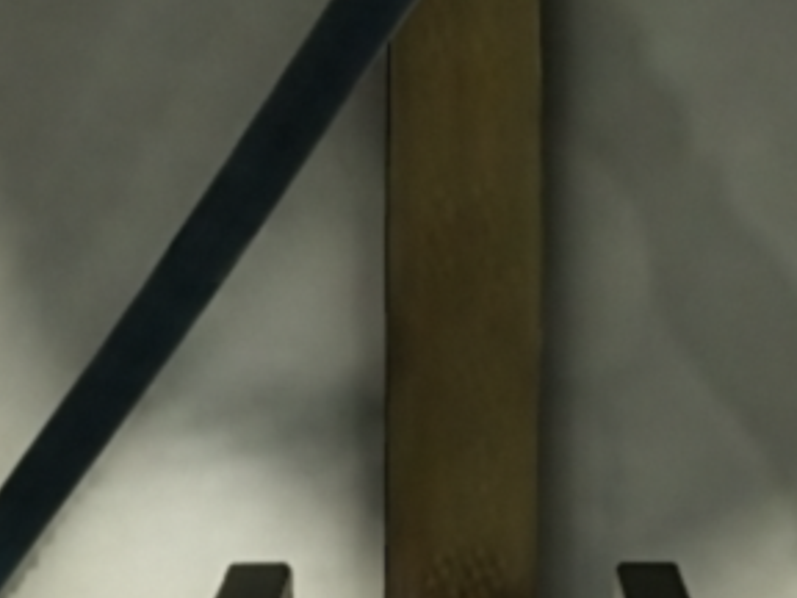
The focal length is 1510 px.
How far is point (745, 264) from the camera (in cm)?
22.4
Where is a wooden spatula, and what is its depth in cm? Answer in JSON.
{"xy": [491, 192], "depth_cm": 21.5}
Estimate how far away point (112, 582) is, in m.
0.239
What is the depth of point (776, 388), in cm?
22.8
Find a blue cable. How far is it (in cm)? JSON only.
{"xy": [87, 433], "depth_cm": 19.1}
